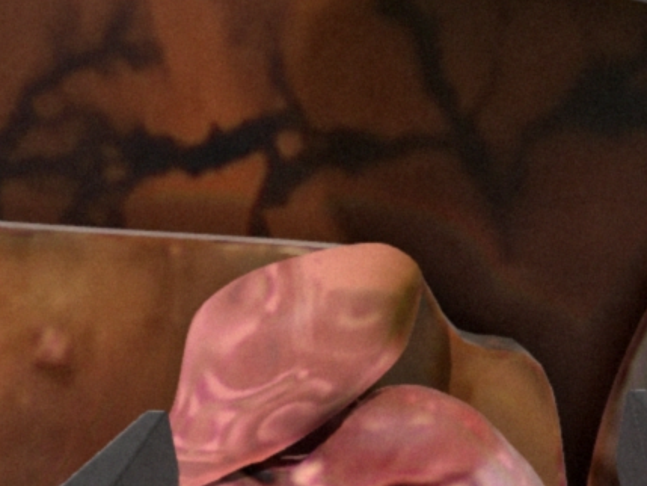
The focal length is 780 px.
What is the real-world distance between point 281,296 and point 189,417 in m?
0.031

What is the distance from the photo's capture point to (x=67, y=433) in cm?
18.6

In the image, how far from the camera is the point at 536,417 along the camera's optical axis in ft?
0.589

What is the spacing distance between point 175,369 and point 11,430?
1.59 inches

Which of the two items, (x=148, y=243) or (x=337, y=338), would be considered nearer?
(x=337, y=338)

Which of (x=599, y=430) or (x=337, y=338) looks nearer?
(x=337, y=338)

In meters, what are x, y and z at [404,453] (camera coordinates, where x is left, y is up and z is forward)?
(-0.016, -0.042, 0.156)

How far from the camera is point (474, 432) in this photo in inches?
6.12

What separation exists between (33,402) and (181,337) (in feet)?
0.121

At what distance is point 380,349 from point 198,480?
0.046 meters

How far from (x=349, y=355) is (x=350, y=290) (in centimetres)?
1.3

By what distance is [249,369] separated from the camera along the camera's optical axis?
0.159 m

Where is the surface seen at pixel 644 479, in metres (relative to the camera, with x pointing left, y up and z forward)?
(-0.042, -0.031, 0.101)

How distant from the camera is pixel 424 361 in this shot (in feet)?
0.592

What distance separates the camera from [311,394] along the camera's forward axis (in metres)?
0.158

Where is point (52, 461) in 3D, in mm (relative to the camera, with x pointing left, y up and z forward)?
(62, -50, 187)

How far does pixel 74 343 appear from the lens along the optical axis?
0.185m

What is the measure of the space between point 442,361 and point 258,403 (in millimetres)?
46

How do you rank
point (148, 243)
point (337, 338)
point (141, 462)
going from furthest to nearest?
1. point (148, 243)
2. point (337, 338)
3. point (141, 462)

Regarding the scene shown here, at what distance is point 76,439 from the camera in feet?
0.612

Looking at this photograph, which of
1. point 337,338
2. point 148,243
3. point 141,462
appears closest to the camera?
point 141,462

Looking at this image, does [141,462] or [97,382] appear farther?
[97,382]

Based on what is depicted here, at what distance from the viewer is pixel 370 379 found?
0.533 feet
